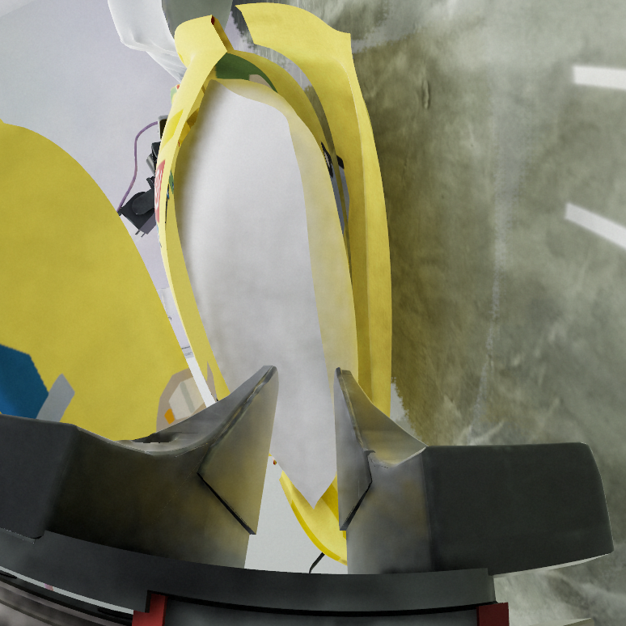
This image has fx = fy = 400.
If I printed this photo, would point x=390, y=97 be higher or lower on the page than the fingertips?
higher
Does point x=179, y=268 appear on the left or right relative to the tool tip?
left
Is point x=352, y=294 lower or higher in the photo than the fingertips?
higher
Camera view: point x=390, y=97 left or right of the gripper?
right
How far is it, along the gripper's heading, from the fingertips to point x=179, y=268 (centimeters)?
13
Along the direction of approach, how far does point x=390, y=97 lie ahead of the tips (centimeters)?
6
